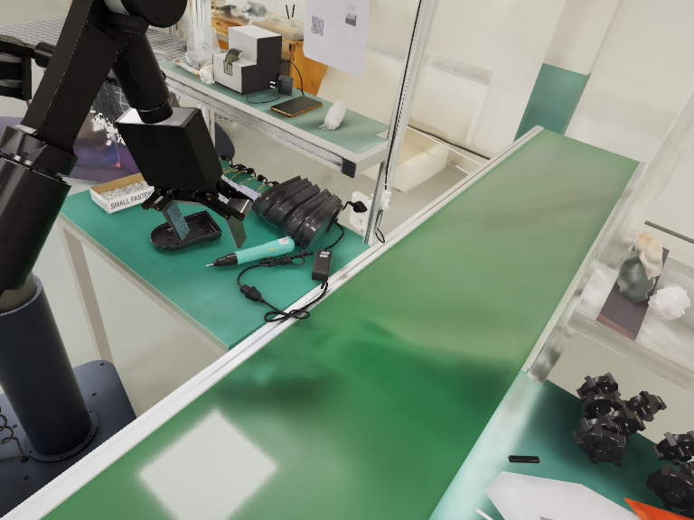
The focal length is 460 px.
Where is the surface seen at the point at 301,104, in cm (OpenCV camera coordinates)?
(-12.7, -43.4, 128.5)

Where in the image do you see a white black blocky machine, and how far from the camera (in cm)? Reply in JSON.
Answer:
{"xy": [248, 63], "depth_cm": 128.5}

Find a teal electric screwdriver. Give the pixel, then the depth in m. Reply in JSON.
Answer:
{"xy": [229, 258], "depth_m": 1.226}

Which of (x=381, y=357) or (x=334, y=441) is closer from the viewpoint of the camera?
(x=334, y=441)

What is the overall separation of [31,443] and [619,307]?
155.5 centimetres

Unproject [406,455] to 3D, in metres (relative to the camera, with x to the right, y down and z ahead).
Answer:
(0.114, 0.378, 0.890)

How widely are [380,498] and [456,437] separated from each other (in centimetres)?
21.0

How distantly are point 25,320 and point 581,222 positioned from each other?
175.2 centimetres

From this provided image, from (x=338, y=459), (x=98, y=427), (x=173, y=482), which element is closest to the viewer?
(x=173, y=482)

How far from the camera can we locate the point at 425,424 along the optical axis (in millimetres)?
949

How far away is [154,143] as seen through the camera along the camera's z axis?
0.54 metres

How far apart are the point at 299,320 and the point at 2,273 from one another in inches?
30.64

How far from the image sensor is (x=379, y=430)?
92.6 centimetres

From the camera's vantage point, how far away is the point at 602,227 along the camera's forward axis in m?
1.70

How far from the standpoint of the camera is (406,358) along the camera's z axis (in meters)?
1.08

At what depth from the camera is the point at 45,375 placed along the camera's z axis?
114.8 cm

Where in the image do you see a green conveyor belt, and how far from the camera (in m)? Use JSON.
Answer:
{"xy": [513, 237], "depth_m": 1.565}

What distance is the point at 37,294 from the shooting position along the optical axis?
1.05 meters

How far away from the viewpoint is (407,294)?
1262 millimetres

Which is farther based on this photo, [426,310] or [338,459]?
[426,310]
